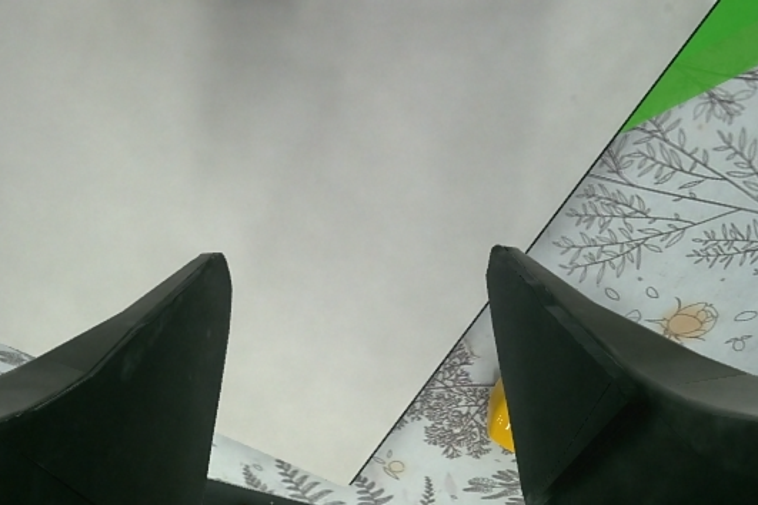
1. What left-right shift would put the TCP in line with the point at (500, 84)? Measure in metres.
Right: 0.048m.
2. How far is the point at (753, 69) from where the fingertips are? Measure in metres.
0.173m.
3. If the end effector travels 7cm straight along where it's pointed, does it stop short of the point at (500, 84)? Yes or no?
Yes.
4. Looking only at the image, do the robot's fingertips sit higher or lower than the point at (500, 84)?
Lower.
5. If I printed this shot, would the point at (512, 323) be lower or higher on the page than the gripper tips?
Lower.
